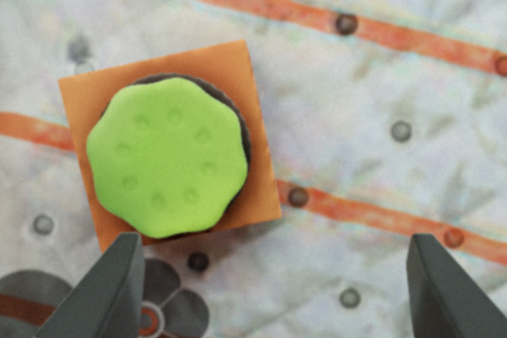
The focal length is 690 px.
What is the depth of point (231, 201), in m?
0.21
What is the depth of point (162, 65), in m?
0.21
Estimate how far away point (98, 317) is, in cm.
12.1
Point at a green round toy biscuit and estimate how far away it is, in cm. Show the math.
Position in the image: (161, 128)
Edges: (153, 83), (180, 232)
Span in the image = √((180 - 153)² + (232 - 83)²) = 151 px
Real span ≈ 4.3 cm
Distance = focal length × real span / span in the image = 690 × 4.3 / 151 = 19.6 cm
